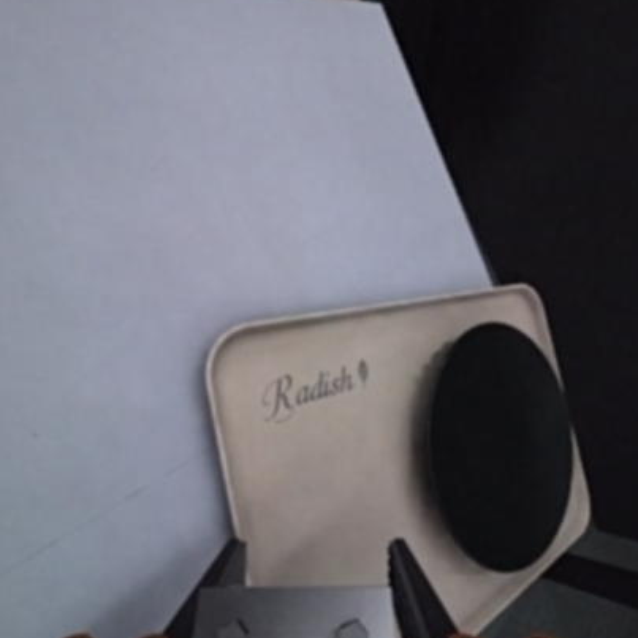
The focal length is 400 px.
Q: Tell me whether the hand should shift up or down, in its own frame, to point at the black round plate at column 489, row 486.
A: Down.
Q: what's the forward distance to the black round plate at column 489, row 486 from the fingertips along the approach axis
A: 17.7 centimetres.
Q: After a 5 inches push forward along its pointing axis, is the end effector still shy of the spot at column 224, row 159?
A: No.
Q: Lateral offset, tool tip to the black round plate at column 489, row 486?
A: Right by 14.5 centimetres.
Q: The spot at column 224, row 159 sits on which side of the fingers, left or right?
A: Left.
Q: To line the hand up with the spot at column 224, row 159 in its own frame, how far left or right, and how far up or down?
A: Left by 6.6 centimetres and up by 22.2 centimetres.
